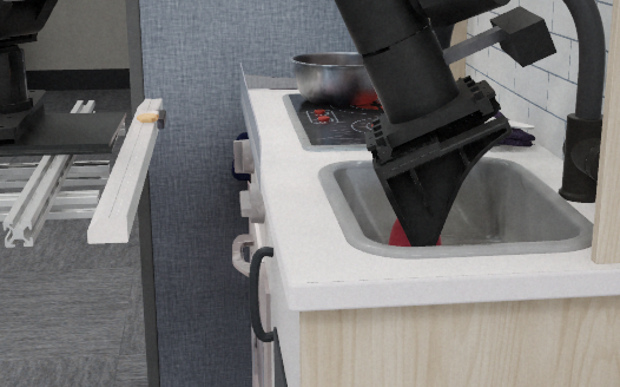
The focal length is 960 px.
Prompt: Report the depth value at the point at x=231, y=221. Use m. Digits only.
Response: 1.35

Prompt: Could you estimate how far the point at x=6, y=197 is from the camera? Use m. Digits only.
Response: 0.83

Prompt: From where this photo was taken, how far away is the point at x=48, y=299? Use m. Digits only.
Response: 2.22

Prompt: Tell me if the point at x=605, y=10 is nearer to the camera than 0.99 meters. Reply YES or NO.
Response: YES

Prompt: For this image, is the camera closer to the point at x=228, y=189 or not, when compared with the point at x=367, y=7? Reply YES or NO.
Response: NO

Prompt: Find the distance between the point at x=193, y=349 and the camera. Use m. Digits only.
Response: 1.40

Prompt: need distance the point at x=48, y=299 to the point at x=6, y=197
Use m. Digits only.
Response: 1.44

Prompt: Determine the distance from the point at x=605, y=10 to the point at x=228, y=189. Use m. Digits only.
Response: 0.68

